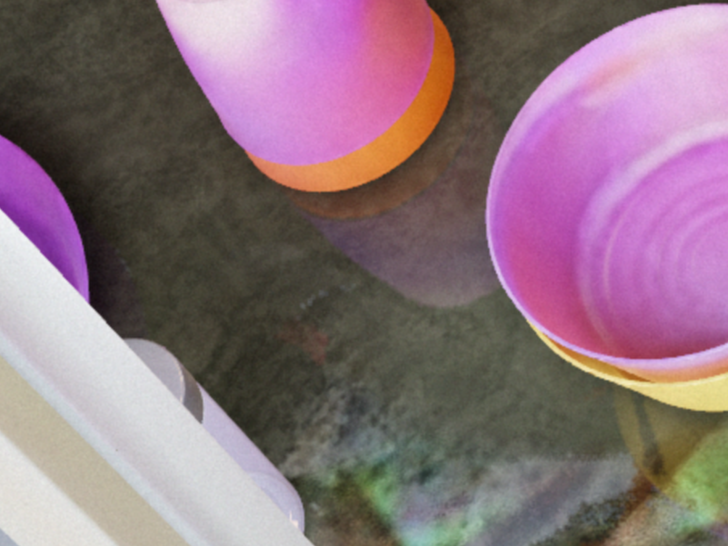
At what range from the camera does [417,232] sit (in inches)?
53.55

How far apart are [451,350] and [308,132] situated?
0.271 feet

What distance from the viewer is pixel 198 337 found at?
137.4cm

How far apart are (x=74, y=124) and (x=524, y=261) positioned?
21.4cm

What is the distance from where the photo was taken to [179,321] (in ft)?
4.527

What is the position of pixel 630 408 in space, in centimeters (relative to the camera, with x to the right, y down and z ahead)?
(8.0, 4.1, 130.0)

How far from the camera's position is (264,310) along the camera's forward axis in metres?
1.369

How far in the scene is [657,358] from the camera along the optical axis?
1.285m

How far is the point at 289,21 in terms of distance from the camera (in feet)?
4.311

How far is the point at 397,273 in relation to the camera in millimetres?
1356

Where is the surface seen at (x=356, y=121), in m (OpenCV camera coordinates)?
(-0.002, -0.047, 1.352)

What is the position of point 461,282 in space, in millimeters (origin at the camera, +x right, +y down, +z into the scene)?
(30, 3, 1345)

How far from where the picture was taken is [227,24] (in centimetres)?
131.1

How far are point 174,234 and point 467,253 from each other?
10.5cm

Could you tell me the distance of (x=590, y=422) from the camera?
1.303 metres
